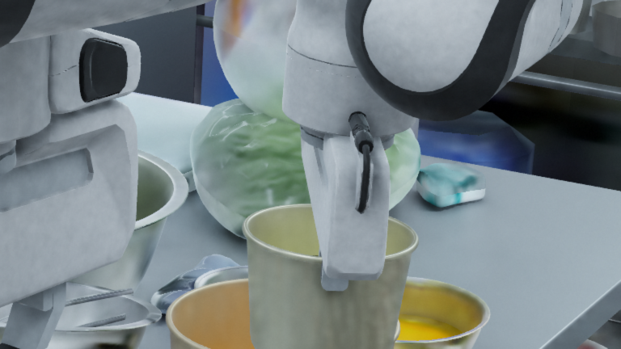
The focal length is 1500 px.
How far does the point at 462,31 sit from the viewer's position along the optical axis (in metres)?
0.79

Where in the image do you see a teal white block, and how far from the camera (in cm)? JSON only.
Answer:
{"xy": [463, 186], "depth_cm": 205.6}

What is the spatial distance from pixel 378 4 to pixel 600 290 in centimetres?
101.9

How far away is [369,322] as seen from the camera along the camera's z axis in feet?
3.43

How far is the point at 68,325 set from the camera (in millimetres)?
1440

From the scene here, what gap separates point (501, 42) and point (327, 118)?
0.566 ft

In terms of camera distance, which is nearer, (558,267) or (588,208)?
(558,267)

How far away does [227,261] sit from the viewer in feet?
5.68

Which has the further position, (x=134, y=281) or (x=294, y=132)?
(x=294, y=132)

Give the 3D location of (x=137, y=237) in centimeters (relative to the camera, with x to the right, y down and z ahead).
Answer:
(-17.4, 6.3, 151.7)

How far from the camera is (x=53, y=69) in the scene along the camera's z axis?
0.53 metres

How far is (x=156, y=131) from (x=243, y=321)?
89.5 cm

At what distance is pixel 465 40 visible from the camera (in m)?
0.79

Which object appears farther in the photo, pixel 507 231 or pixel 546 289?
pixel 507 231

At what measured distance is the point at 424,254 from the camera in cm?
185.4

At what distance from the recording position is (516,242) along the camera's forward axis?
6.282 feet

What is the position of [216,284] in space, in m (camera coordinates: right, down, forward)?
(-0.085, 0.100, 1.357)

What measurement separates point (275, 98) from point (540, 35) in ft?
3.52
